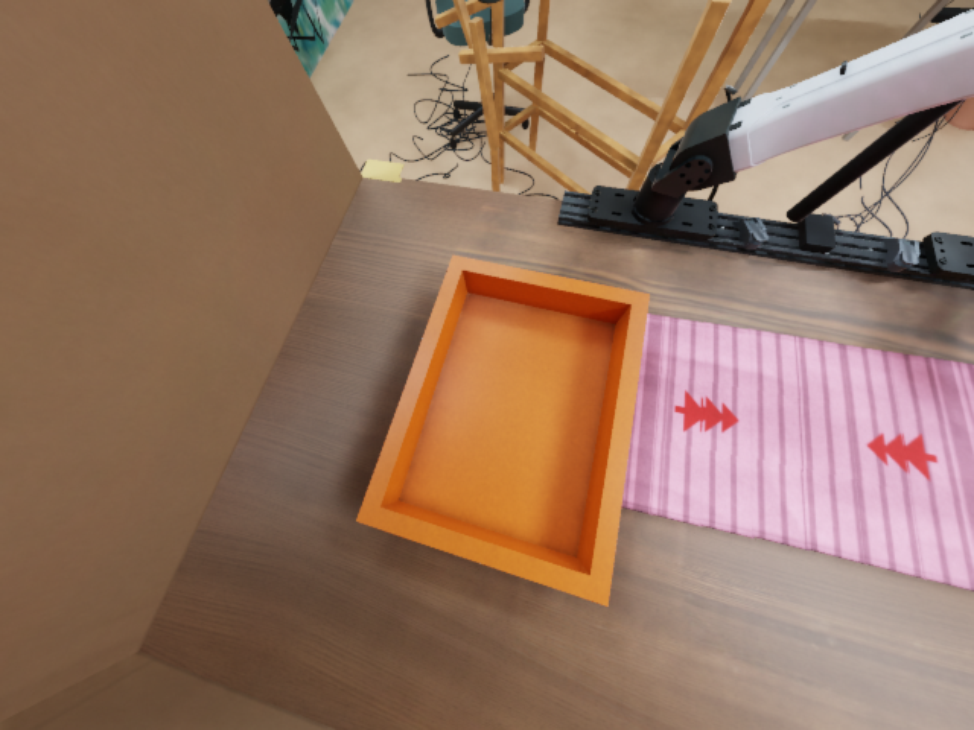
Input: What does the orange container measure across? Report lengths in millimetres.
Output: 285 mm
Input: Find the depth of the orange container. Report lengths in millimetres.
Output: 465 mm
